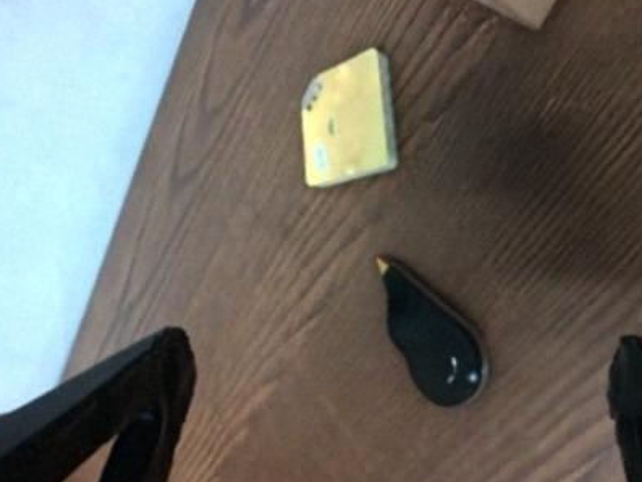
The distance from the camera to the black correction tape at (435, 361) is 27.1 centimeters.
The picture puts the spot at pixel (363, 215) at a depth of 33.5 centimeters.
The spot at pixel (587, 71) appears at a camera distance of 21.5 centimeters.
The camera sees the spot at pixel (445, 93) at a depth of 28.0 centimeters.
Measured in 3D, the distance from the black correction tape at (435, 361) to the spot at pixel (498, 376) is 3.5 centimeters.
